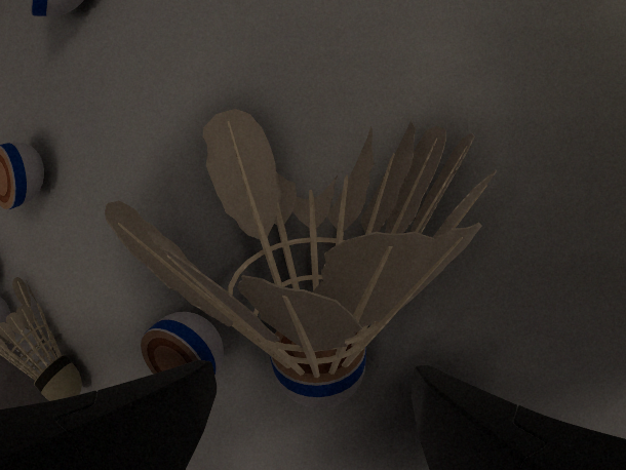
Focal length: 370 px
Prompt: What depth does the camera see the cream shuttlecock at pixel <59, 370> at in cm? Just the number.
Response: 15.4

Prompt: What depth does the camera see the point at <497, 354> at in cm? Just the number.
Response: 10.1

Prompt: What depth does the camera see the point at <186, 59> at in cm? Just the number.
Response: 9.9

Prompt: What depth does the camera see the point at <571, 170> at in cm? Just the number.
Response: 7.8

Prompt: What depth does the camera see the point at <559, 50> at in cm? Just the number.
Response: 6.9

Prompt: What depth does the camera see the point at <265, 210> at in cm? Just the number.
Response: 9.3

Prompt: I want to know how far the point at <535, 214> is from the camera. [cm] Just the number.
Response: 8.5

